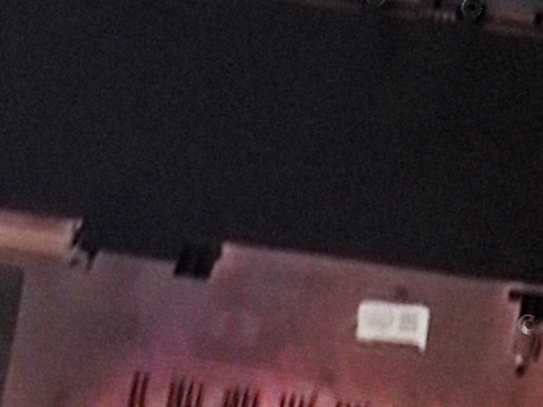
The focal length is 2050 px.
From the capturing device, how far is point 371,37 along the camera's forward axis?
2.167 feet

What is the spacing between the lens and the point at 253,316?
2.162 ft

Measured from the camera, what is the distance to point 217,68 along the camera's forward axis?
661 millimetres

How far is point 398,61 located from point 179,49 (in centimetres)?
7.1

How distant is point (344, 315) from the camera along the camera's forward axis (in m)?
0.658

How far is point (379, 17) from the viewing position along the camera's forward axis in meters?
0.661

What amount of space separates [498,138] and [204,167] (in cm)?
9.5

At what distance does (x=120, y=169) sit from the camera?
661mm

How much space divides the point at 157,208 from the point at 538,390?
0.135 m

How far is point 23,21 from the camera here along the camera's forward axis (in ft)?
2.174

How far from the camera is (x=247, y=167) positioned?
66.0cm

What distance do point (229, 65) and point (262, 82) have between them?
0.039 ft

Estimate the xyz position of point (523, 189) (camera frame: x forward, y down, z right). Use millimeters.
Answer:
(658, -4, 81)

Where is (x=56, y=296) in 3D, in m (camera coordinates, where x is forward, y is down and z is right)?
(0.660, 0.030, -0.069)

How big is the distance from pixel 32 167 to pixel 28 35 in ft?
0.140

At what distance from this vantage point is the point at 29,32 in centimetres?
66.2

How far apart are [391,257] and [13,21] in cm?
14.4

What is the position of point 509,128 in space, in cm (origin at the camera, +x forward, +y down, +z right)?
(65.9, -2.4, 7.6)
